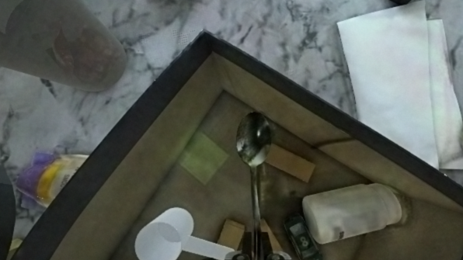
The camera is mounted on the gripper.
Longest visible extent of the white bottle at pixel (348, 213)? It measures roughly 86 millimetres.
How do the spoon at pixel (250, 146) and the white bottle at pixel (348, 213) compare, which is closer to the camera? Closer: the spoon
what depth is the paper towel at pixel (453, 126) at Its depth is about 251 millimetres.
